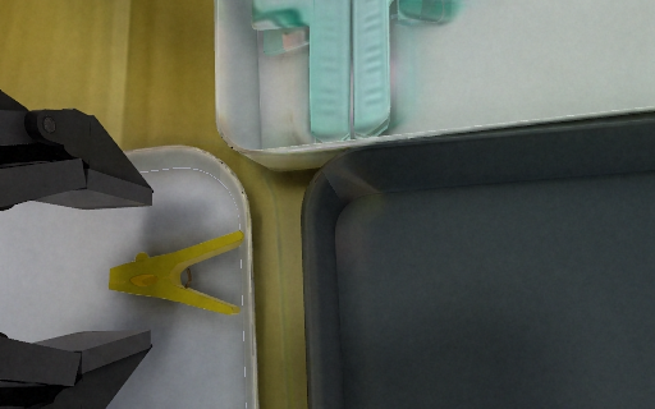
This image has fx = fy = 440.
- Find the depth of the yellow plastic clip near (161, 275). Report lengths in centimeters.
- 17.8cm.
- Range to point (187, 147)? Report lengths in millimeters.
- 188mm.
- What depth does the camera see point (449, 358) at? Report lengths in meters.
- 0.168m.
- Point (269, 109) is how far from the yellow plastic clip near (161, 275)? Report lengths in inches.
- 3.4in.
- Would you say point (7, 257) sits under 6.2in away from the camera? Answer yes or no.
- No.
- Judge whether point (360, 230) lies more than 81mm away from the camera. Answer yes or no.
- Yes.
